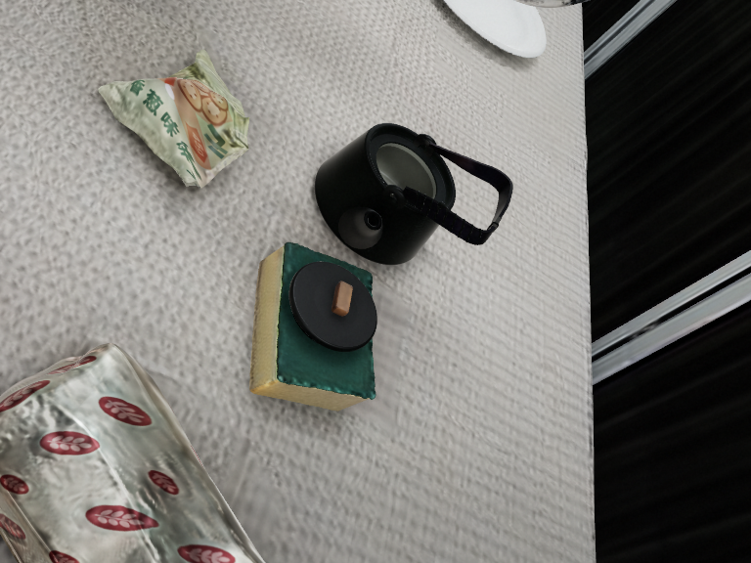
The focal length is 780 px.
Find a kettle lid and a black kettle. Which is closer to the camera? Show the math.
Kettle lid: pixel (338, 303), depth ≈ 45.2 cm
Black kettle: pixel (390, 181), depth ≈ 60.1 cm
Comparison: 45.2 < 60.1
Closer to the camera: kettle lid
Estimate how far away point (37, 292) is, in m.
0.395
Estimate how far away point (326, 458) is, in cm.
44.6
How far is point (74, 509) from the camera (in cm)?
31.8
